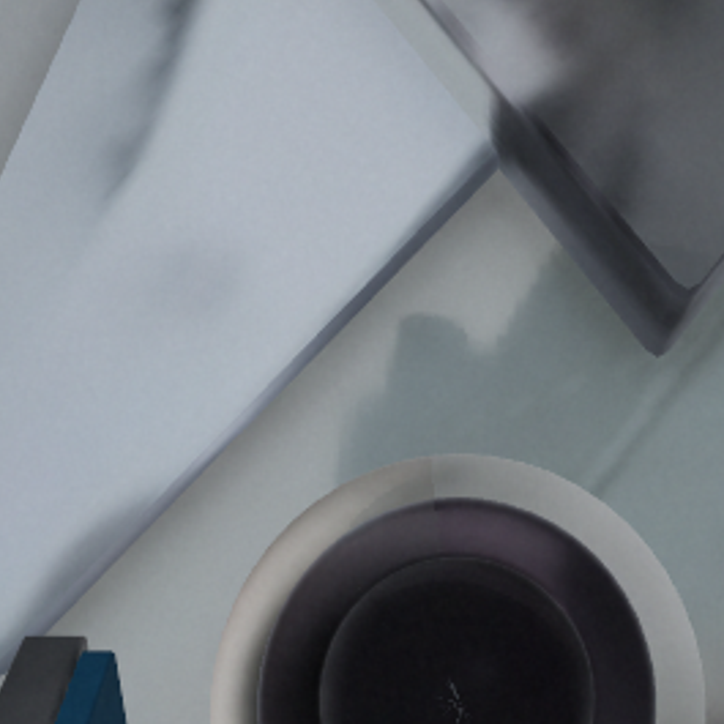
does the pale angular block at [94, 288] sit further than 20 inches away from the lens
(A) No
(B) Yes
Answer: A
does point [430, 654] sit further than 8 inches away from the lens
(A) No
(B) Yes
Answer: A
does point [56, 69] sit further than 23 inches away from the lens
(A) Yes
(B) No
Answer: B
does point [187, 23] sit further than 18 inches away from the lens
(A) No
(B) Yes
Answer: A
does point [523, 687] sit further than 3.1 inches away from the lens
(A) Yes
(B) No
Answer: A
